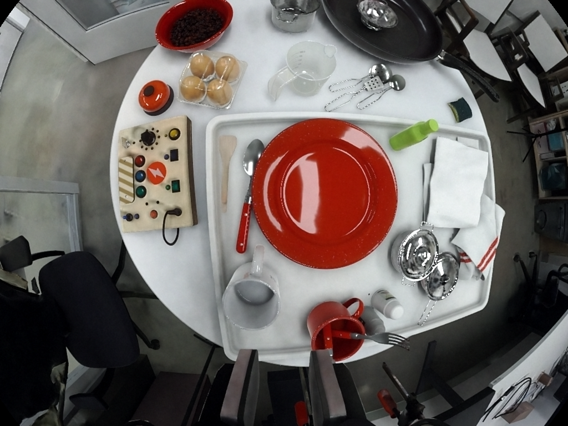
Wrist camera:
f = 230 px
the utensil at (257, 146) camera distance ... 372mm
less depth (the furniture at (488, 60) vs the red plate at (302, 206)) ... the red plate
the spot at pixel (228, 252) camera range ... 394mm
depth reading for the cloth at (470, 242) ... 388mm
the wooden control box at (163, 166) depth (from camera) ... 358mm
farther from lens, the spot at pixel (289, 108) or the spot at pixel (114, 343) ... the spot at pixel (114, 343)
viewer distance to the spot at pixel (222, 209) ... 389mm
